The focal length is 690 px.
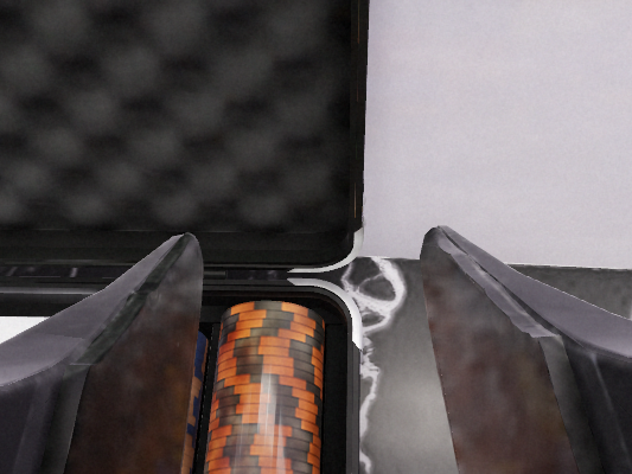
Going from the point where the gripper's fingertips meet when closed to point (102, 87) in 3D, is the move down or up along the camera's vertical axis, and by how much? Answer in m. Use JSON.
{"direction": "up", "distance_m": 0.042}

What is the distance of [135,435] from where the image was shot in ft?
0.32

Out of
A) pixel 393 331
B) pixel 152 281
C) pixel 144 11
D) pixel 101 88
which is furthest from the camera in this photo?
pixel 393 331

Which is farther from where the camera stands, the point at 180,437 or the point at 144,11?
the point at 144,11

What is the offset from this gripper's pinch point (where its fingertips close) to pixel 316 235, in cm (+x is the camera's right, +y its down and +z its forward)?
(0.2, 0.3, 11.7)

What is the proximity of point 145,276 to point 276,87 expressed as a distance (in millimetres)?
106

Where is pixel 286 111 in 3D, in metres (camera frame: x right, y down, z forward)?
(-0.009, -0.038, 0.213)

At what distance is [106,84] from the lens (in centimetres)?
20.8

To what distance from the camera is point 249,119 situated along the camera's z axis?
22.0 centimetres

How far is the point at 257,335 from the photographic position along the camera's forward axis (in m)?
0.24

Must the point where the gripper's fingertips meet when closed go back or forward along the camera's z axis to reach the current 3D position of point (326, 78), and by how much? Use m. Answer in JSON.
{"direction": "forward", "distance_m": 0.059}

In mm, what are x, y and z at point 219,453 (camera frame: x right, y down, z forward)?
(-31, 69, 223)

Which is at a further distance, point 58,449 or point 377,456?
point 377,456

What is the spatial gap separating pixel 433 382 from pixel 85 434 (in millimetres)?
210

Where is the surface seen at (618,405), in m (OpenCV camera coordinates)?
(0.030, 0.017, 0.069)

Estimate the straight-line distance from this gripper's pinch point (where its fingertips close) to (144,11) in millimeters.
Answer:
85

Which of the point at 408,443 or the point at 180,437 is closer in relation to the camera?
the point at 180,437

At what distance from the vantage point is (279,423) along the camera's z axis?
22.4cm

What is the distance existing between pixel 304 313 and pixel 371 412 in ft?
0.17

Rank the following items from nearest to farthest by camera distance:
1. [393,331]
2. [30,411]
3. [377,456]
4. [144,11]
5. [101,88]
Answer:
[30,411] < [144,11] < [101,88] < [377,456] < [393,331]

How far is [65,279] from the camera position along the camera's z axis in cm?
26.0

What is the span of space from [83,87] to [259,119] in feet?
0.18

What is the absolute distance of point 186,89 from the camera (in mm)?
211

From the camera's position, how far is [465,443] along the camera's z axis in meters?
0.12

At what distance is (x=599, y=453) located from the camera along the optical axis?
74mm

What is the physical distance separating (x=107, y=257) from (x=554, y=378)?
0.21 meters

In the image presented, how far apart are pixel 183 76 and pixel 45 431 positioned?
151 millimetres
